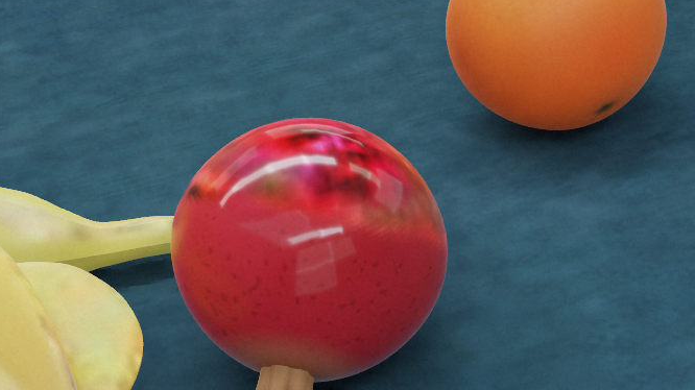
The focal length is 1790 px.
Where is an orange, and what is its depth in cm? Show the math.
Pixel: (602, 21)
Endpoints: (445, 34), (665, 34)
Apparent size = 665 - 445 = 220 px
Physical size ≈ 7.6 cm
Depth = focal length · physical size / apparent size = 1790 · 7.6 / 220 = 61.8 cm
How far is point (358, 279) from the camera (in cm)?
47.8
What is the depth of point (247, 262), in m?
0.480
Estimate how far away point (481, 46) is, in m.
0.612
